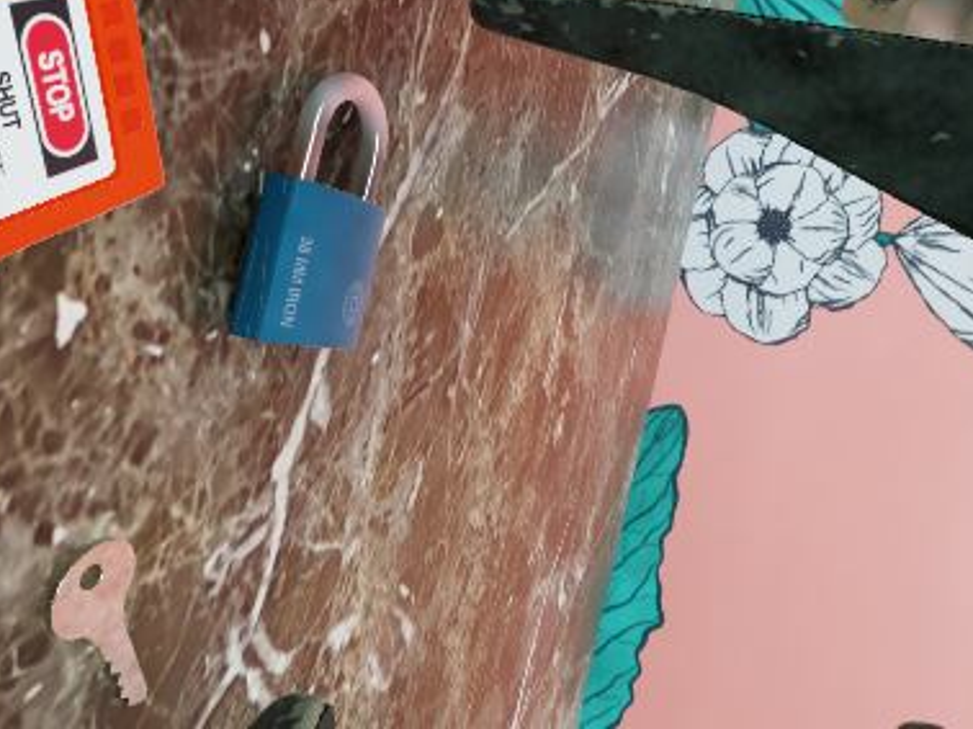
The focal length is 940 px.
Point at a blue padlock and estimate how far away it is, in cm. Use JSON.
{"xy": [312, 282], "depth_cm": 19.6}
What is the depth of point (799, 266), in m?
0.61
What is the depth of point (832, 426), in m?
0.59
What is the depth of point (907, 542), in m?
0.57
